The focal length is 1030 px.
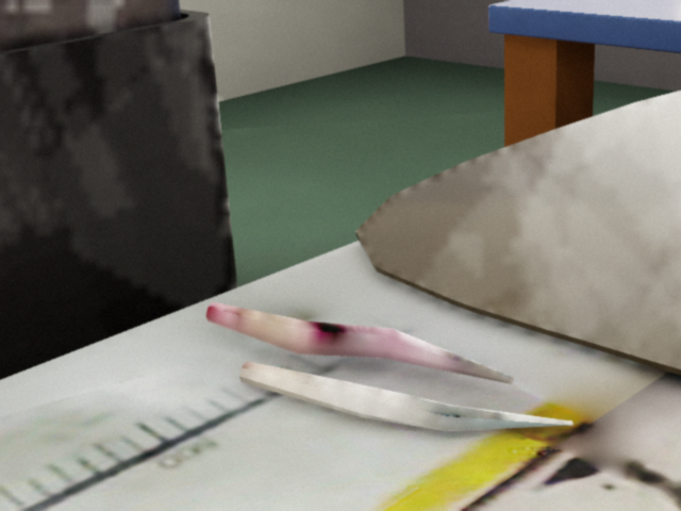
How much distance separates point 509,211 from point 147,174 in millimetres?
165

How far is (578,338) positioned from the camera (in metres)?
0.227

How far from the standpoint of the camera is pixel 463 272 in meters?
0.267

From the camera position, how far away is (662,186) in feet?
1.057

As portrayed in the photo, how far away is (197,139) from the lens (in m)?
0.424

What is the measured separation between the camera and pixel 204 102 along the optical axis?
0.422 meters

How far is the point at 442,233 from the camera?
294 mm

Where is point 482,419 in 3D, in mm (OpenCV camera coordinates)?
(27, 32, 198)

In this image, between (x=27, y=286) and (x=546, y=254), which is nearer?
(x=546, y=254)

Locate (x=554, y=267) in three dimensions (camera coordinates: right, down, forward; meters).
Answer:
(0.055, 0.003, 0.266)

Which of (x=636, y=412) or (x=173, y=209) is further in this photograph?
(x=173, y=209)

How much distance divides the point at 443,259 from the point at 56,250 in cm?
17.9

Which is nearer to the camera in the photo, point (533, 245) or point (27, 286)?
point (533, 245)

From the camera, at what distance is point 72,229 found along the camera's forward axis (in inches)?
15.53

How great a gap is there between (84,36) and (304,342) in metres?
0.214

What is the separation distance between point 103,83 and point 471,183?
0.488 feet

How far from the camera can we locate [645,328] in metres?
0.229
